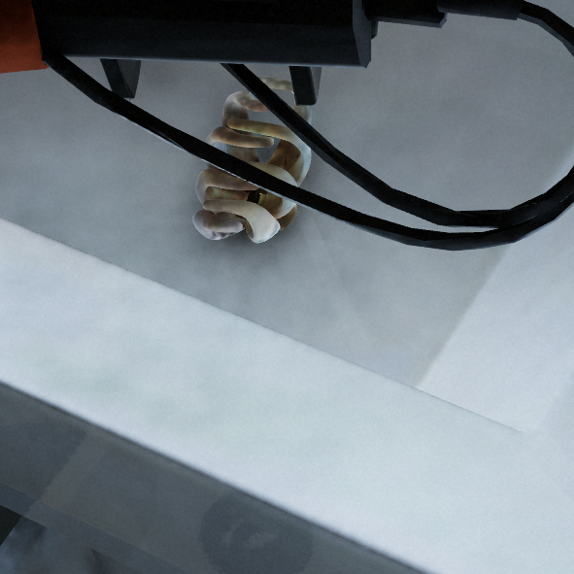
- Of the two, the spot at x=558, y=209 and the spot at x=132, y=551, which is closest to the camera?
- The spot at x=558, y=209
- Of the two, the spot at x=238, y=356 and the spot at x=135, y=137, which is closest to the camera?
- The spot at x=238, y=356
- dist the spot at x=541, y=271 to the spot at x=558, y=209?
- 0.138 m
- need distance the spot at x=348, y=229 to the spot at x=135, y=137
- 0.098 m
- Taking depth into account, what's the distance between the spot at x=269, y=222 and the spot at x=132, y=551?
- 0.124 m
